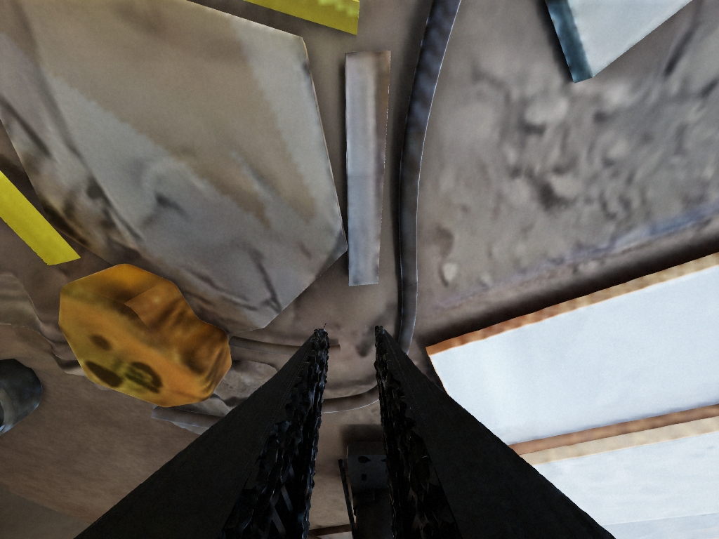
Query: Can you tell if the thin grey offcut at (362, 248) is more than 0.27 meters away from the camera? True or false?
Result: False
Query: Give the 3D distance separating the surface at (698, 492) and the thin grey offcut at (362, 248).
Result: 0.362 meters
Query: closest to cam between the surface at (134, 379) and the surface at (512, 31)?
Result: The surface at (512, 31)
